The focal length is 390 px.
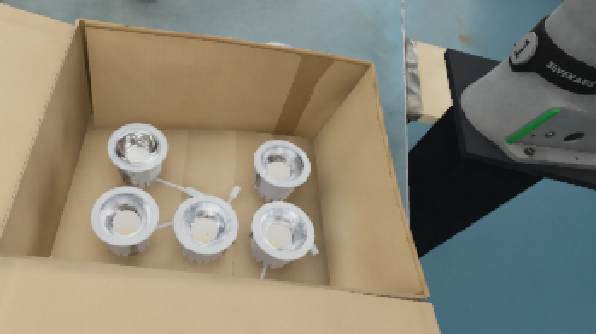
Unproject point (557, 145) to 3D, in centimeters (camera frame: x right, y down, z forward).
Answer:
(36.7, -2.9, 65.4)

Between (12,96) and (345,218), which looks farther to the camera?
(345,218)

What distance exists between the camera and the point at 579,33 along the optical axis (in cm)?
53.8

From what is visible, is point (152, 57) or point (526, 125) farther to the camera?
point (526, 125)

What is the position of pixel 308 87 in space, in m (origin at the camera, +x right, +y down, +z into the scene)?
(0.008, -0.096, 0.481)

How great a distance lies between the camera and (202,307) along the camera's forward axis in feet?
0.827

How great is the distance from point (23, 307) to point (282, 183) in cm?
27.6

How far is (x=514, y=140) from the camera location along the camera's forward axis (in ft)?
2.080

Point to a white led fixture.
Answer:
(282, 174)

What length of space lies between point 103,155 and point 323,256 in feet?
0.949

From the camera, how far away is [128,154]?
0.408 m

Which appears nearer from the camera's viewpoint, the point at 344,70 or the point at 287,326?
the point at 287,326

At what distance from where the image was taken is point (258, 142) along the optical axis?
520mm

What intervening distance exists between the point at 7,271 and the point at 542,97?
645 millimetres

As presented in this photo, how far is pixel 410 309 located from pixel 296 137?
29.4 centimetres

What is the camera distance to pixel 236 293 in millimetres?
266

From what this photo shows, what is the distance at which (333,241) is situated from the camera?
0.444 metres

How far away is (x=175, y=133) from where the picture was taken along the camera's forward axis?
48.6cm
